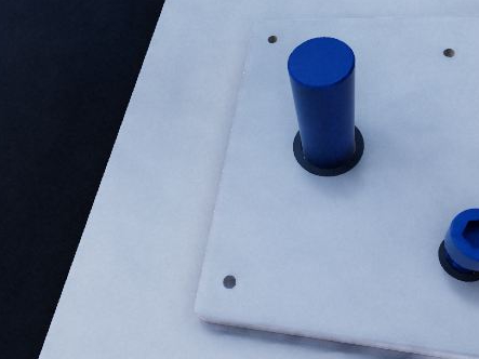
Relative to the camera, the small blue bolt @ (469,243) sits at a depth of 0.10 m.
